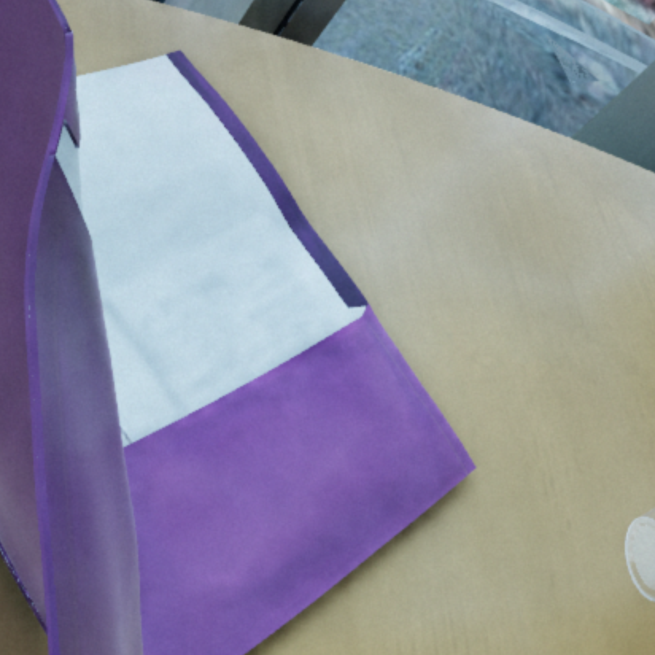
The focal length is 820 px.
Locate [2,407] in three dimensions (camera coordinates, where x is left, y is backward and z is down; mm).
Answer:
(81, -193, 21)

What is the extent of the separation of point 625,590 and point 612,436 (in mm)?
106

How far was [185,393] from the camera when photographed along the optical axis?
0.36 meters

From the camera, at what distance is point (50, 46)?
10.4cm

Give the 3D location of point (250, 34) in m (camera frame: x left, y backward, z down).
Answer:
(0.047, -0.521, -0.196)

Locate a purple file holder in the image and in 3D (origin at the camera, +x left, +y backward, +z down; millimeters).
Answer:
(167, 304), at (75, -381, -11)

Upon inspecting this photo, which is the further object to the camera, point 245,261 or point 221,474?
point 245,261

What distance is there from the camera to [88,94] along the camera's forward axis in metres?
0.41

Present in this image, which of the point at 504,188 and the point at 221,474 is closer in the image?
the point at 221,474

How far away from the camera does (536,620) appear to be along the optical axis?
0.42 metres

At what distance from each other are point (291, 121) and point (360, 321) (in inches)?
5.70

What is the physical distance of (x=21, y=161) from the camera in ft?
0.43

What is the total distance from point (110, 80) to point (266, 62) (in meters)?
0.12

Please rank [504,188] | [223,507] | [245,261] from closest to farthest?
1. [223,507]
2. [245,261]
3. [504,188]

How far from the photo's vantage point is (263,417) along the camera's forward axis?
1.247 ft

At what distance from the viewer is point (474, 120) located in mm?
620

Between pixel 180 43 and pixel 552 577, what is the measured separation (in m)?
0.39

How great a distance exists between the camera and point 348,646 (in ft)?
1.16
